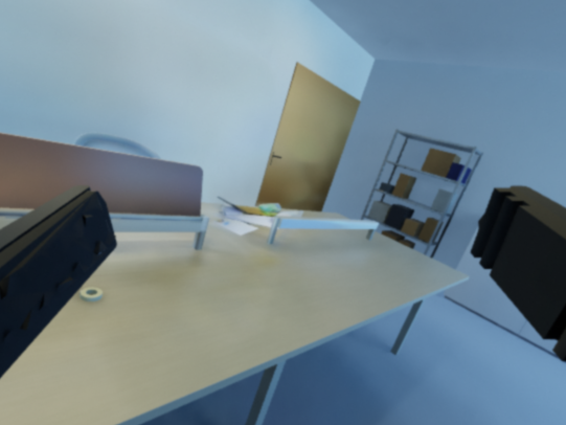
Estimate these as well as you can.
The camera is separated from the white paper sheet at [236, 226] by 1.57 metres.
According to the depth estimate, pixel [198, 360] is 0.64 metres from the camera.
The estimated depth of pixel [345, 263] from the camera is 1.54 metres.
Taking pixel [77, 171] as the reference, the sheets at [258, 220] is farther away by 0.97 metres.
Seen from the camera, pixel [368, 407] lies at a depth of 1.65 metres.
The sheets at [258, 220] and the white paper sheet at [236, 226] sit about 0.24 metres from each other.
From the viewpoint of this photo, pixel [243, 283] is 1.02 metres away.
